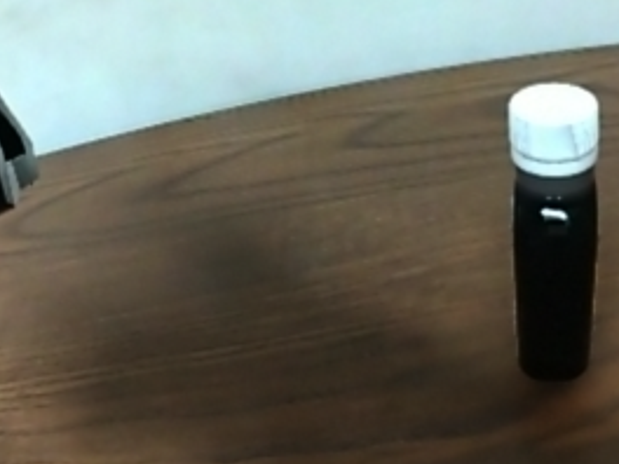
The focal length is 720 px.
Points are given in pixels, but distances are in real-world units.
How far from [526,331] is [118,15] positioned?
0.39 meters

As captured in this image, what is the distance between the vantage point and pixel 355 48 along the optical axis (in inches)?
20.60

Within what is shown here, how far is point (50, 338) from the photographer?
365 mm

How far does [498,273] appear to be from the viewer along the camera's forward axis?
33.0cm

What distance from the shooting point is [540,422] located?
0.26m

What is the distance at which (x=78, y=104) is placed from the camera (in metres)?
0.54

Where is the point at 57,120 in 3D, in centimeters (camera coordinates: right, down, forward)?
(-20.3, -9.1, 55.0)

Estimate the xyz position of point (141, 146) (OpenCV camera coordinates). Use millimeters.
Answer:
(-126, -65, 529)

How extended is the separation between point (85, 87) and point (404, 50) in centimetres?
24.6

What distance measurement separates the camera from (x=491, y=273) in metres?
0.33

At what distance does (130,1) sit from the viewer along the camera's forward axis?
497 mm

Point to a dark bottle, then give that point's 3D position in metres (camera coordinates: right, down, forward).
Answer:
(542, 291), at (0.080, 0.020, 0.238)

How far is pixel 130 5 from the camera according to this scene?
50.0 centimetres
